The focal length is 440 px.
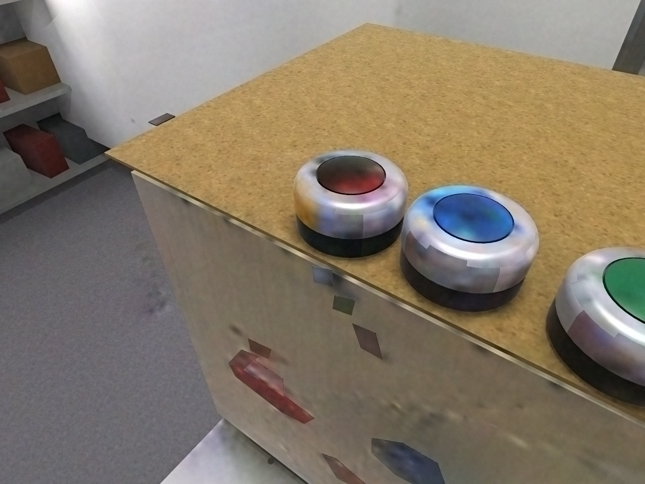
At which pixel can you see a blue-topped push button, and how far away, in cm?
(487, 285), 22.0 cm

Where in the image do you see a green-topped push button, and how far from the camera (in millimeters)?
(576, 329), 198 millimeters

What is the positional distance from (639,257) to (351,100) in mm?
295

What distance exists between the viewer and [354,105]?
1.402 feet

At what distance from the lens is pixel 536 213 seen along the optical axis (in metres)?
0.299

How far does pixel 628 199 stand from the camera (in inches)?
12.14

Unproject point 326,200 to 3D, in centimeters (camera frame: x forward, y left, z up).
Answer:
(25.1, -0.2, 2.4)

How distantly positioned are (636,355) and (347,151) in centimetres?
18.9

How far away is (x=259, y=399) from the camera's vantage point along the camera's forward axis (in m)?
0.476

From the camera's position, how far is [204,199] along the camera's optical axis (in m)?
0.317

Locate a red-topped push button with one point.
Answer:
[314, 207]

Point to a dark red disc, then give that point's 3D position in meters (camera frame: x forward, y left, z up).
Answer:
[340,173], at (0.265, -0.011, 0.041)

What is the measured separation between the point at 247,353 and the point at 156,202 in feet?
0.541

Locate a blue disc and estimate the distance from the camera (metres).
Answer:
(496, 224), 0.228 metres

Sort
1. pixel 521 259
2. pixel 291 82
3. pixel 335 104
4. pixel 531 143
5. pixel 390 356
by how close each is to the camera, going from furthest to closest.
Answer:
1. pixel 291 82
2. pixel 335 104
3. pixel 531 143
4. pixel 390 356
5. pixel 521 259

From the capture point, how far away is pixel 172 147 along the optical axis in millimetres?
372

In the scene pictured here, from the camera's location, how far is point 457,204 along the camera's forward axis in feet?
0.789

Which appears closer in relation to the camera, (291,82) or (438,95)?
(438,95)

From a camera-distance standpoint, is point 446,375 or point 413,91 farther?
point 413,91

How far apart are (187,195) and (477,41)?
86.1cm

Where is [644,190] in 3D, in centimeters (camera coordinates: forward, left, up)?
(31.6, -23.1, 3.7)

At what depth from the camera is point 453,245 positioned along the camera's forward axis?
221 millimetres
